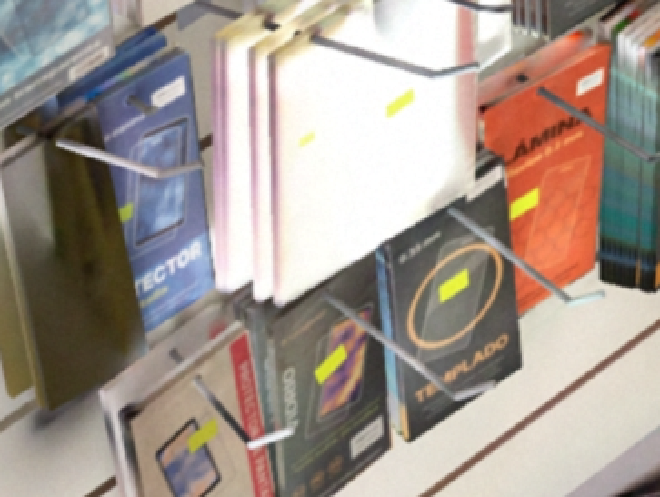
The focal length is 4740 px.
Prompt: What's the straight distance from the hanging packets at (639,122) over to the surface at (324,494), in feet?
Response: roughly 0.9ft

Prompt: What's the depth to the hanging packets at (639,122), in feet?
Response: Close to 8.9ft.

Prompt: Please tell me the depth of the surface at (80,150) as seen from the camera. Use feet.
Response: The surface at (80,150) sits about 7.7ft away.

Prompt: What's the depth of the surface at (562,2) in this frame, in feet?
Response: That's 8.6ft.

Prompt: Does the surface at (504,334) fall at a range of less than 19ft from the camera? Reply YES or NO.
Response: YES

